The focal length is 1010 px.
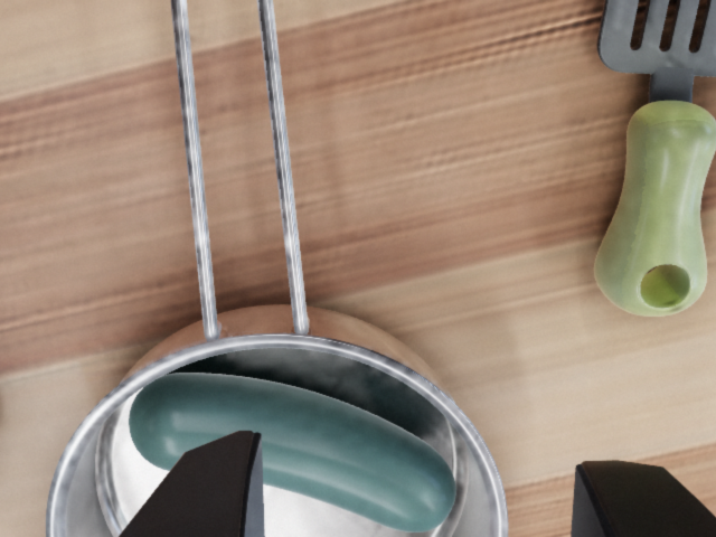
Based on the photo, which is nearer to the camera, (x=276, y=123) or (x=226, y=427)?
(x=276, y=123)

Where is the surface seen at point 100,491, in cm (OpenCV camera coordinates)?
(-6.2, 5.3, 24.2)

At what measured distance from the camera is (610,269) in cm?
21.2

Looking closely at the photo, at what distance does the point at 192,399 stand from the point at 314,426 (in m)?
0.026

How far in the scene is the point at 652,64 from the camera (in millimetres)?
209

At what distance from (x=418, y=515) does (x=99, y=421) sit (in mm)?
71

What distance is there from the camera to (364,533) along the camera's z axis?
0.251m

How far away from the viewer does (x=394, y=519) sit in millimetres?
220

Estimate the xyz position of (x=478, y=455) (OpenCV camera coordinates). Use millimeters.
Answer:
(25, 39, 211)

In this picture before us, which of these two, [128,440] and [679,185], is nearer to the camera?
[679,185]

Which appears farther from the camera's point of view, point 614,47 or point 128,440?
point 128,440

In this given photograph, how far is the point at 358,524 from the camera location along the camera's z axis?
0.250m

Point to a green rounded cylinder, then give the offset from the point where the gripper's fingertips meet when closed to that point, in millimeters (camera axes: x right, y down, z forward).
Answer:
(185,407), offset (-45, -6, 63)

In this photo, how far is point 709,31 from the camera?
20.5 cm

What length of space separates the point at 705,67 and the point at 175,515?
0.479ft

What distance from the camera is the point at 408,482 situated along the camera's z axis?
217 mm

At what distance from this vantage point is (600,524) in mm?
127

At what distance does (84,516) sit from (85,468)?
0.012 metres
